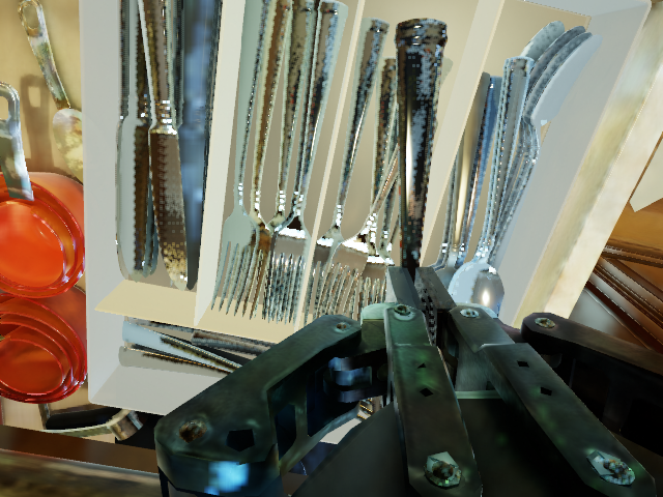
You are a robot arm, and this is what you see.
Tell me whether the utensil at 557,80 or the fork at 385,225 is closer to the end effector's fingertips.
the fork
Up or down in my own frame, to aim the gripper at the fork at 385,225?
down
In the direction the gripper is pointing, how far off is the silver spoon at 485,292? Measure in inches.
5.0 inches
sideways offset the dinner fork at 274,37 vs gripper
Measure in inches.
2.5 inches to the left
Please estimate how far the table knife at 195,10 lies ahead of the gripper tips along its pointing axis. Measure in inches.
4.9 inches
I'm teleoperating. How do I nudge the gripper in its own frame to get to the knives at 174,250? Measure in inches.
5.5 inches to the left, 1.3 inches down and 5.4 inches forward
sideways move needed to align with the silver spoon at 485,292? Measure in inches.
3.2 inches to the right
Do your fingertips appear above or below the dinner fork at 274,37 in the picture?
below
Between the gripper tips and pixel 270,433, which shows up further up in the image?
the gripper tips
